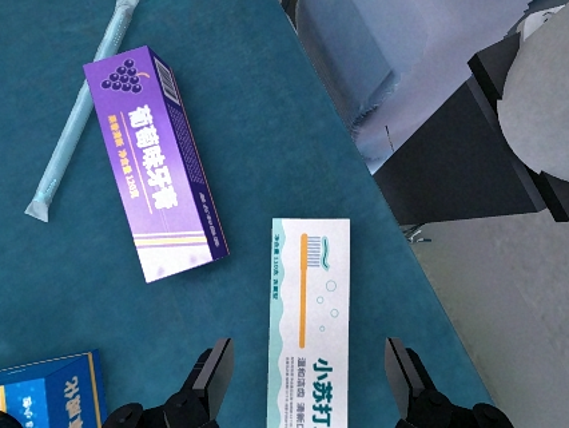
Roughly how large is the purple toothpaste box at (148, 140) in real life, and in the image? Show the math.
True size ≈ 18.2 cm
Edge pixels: (121, 53), (188, 268)
Size in the image = √((188 - 121)² + (268 - 53)²) = 225 px
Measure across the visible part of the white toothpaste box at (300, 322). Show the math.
True size ≈ 5.8 cm
Edge pixels: (269, 322), (348, 324)
Size in the image = √((348 - 269)² + (324 - 322)²) = 79 px
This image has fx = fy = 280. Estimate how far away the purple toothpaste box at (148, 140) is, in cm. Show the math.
Depth = focal length · true size / size in the image = 280 · 18.2 / 225 = 22.6 cm
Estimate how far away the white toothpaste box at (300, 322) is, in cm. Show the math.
Depth = focal length · true size / size in the image = 280 · 5.8 / 79 = 20.6 cm
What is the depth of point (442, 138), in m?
0.338
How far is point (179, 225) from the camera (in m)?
0.213
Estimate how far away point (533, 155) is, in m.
0.236
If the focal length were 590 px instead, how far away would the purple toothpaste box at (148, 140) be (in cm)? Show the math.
Depth = focal length · true size / size in the image = 590 · 18.2 / 225 = 47.7 cm
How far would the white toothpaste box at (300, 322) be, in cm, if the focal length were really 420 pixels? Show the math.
Depth = focal length · true size / size in the image = 420 · 5.8 / 79 = 30.8 cm
